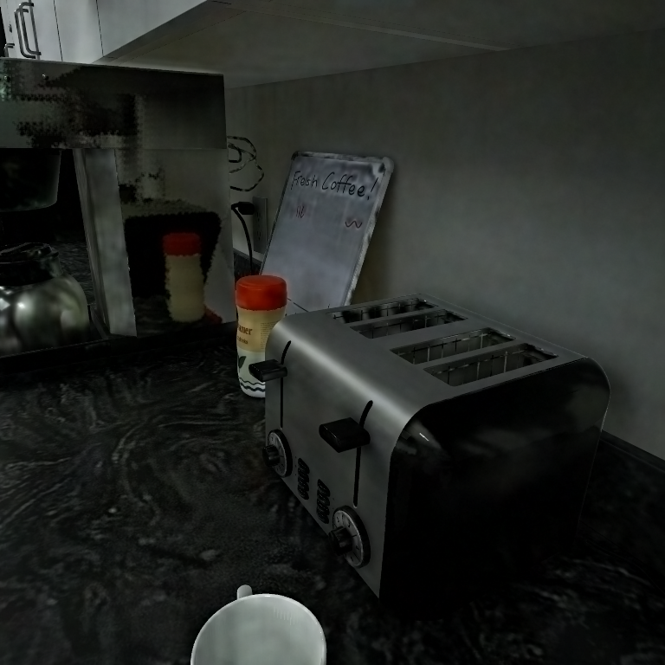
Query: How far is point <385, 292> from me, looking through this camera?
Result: 78.6 centimetres
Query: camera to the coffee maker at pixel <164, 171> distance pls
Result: 79.9 centimetres
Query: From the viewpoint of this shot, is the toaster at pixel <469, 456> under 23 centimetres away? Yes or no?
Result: no
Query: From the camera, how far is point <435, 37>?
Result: 48.6 centimetres
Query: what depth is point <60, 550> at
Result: 48.2 centimetres
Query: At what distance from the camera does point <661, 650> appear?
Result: 40.5 centimetres
